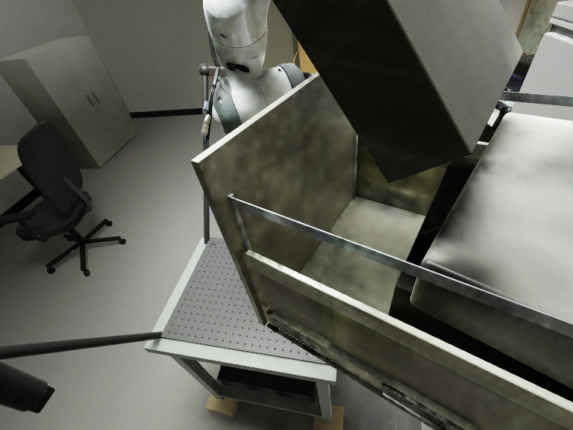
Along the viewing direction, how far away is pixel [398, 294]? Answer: 0.281m
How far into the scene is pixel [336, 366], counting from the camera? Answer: 0.387m
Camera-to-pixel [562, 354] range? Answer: 0.184m
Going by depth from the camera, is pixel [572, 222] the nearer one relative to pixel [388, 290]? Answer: yes
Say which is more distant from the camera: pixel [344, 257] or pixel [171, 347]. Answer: pixel [171, 347]
